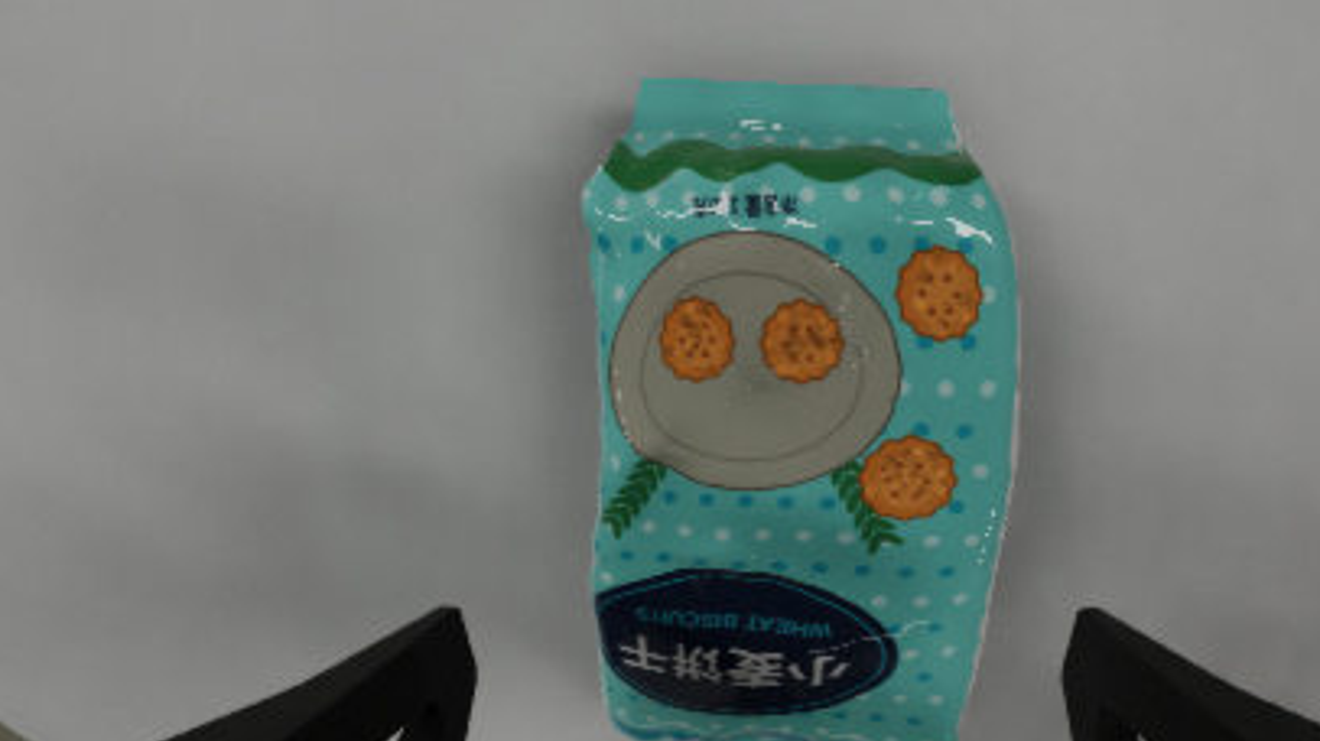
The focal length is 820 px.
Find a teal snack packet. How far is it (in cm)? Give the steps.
Location: (759, 326)
Edge pixels: (601, 442), (1016, 442)
Span in pixels = 1016 - 601 = 415 px
Real span ≈ 7.3 cm
Distance = focal length * real span / span in pixels = 820 * 7.3 / 415 = 14.4 cm
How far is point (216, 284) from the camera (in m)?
0.186
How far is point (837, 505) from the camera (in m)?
0.145
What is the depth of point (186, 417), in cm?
19.8
